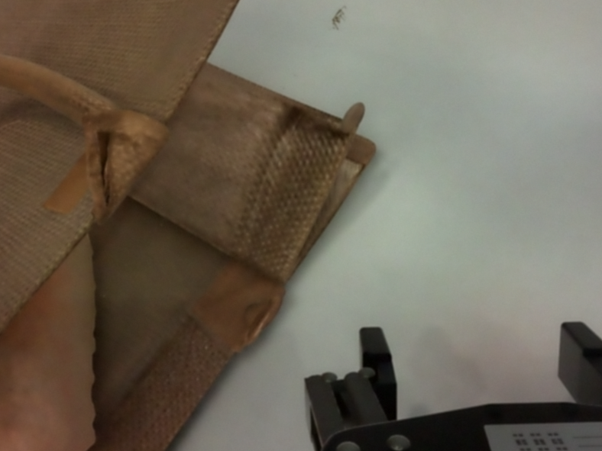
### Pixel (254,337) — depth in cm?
approximately 27.1 cm

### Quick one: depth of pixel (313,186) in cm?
approximately 27.5 cm

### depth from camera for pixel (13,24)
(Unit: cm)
approximately 31.5 cm

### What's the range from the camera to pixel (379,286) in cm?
approximately 28.1 cm

